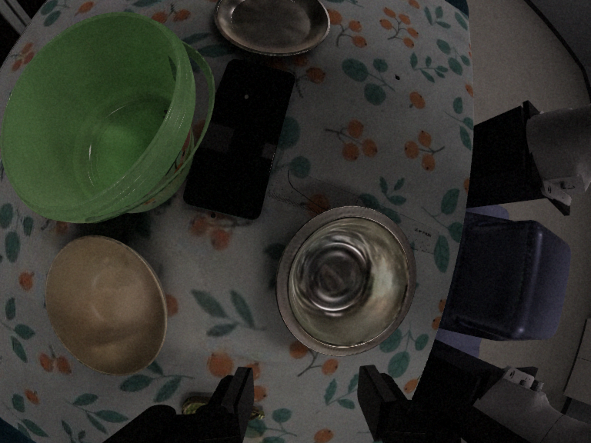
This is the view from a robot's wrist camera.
The green plastic bucket at pixel (104, 65) appears at a camera distance of 16.5 centimetres.
The straight-line distance between the beige bowl at pixel (113, 279) and the stainless steel bowl at pixel (335, 284) is 21.8 centimetres.
In this image, the depth of the stainless steel bowl at pixel (335, 284) is roughly 26.6 centimetres.
The distance from the camera to the black smartphone at pixel (224, 159) comes out to 24.3 centimetres.
Depth-wise, of the beige bowl at pixel (113, 279) and the point at (416, 113), the nearer is the beige bowl at pixel (113, 279).
